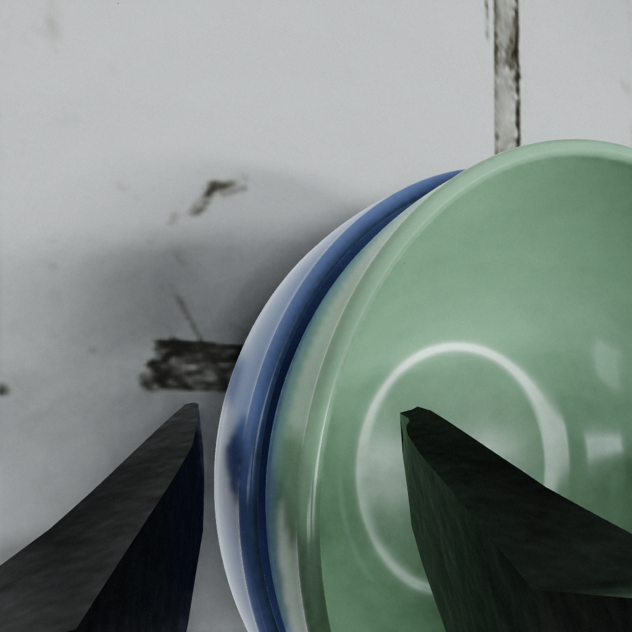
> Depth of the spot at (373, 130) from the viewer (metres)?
approximately 0.202 metres
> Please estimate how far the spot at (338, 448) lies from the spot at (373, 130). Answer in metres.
approximately 0.099 metres
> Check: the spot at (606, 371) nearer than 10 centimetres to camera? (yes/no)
no
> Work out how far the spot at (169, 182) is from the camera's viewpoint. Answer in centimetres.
approximately 17.1 centimetres
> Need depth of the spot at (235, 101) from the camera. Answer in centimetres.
approximately 18.1 centimetres
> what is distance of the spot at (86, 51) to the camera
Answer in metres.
approximately 0.163 metres
